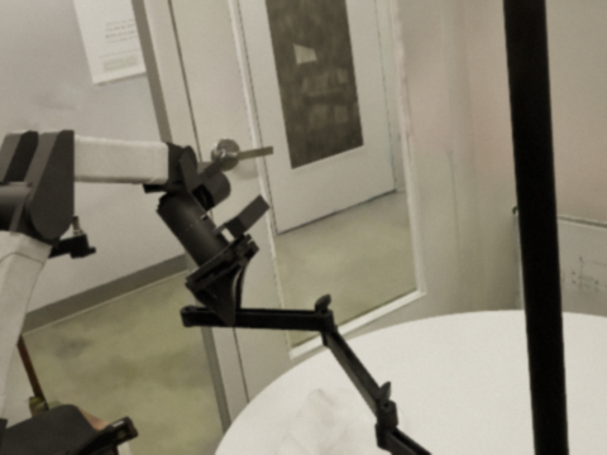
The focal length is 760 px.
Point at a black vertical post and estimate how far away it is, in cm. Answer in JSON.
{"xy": [527, 96], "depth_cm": 52.7}
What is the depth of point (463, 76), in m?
2.466
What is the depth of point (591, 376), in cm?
125.4
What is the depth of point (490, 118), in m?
2.462
